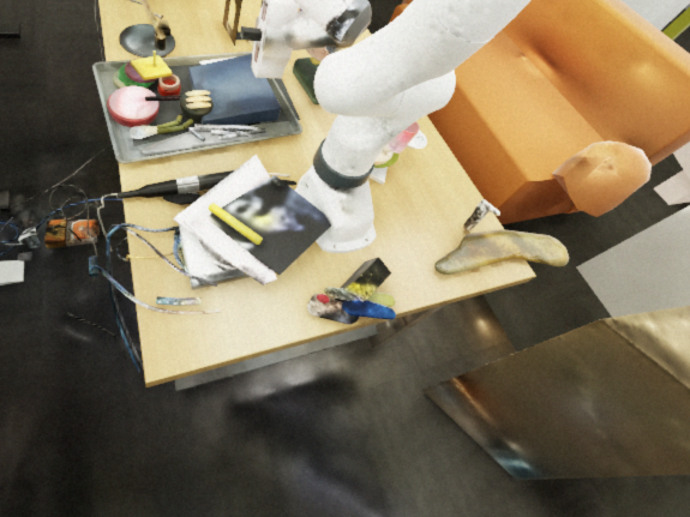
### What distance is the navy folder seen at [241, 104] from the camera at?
0.930 meters from the camera.

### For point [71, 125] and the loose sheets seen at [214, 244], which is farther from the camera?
That's point [71, 125].

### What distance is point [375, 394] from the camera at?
I'd estimate 1.561 meters.

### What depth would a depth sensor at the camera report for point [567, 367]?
About 1.141 meters from the camera.

